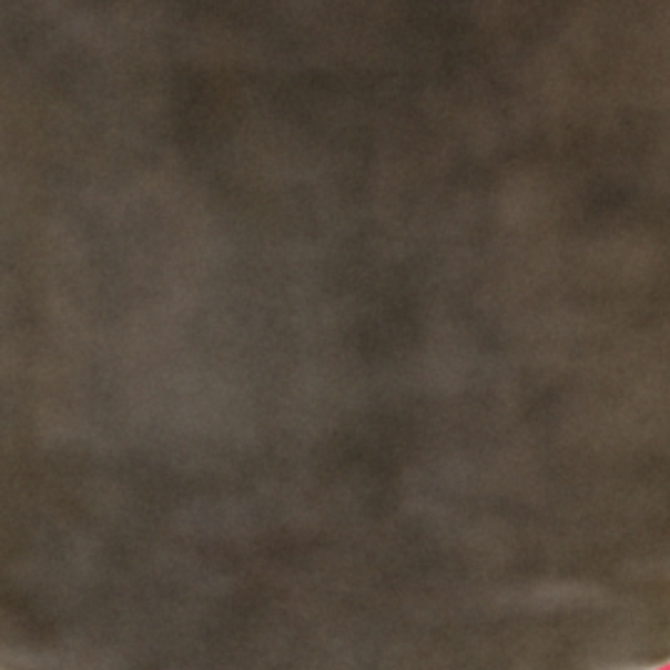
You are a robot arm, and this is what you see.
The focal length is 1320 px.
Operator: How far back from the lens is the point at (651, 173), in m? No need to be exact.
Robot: Close to 0.05m.
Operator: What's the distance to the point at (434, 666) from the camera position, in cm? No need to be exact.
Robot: The camera is 6cm from the point at (434, 666).
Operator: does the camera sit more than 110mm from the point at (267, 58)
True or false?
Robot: false
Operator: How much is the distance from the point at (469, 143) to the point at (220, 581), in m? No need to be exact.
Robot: It's about 0.02m.
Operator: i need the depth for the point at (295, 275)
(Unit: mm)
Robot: Somewhere near 48mm.
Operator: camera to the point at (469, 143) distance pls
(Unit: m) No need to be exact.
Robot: 0.05m, roughly.
